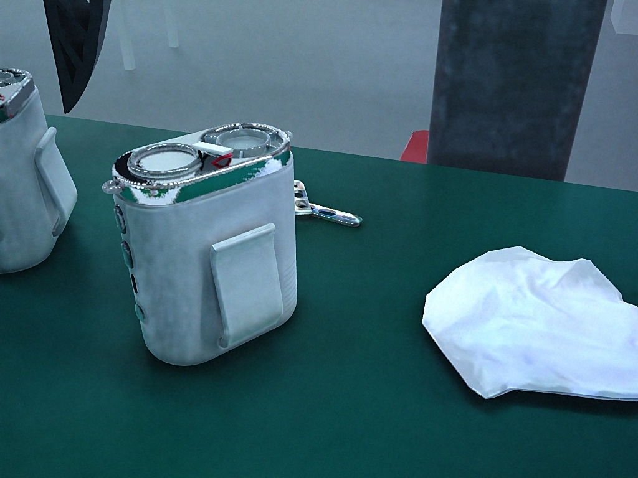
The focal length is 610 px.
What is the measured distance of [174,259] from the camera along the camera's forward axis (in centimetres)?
21.0

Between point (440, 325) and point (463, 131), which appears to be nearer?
point (440, 325)

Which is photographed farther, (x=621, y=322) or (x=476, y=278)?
(x=476, y=278)

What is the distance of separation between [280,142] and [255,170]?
24mm

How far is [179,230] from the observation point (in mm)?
204

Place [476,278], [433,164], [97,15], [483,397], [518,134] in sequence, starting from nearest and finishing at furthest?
[483,397], [97,15], [476,278], [518,134], [433,164]

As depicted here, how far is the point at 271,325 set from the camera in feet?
0.831

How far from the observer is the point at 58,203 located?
0.976ft

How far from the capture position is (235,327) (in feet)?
0.745

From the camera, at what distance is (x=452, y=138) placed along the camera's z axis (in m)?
0.433

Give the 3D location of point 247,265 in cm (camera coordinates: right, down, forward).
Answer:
(-2.6, 1.0, 22.2)

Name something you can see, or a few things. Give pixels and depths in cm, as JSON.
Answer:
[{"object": "crumpled white tissue", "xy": [577, 317], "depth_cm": 24.4}, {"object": "perforated metal strip", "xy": [299, 189], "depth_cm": 35.9}, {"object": "slotted metal strip", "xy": [336, 218], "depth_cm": 33.2}]

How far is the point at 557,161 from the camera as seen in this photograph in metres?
0.418

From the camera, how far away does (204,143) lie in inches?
8.49

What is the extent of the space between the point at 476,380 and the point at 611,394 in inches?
1.84

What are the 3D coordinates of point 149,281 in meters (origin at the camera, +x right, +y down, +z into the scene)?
(-0.061, 0.015, 0.216)

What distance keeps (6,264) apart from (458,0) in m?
0.303

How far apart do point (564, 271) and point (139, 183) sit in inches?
7.38
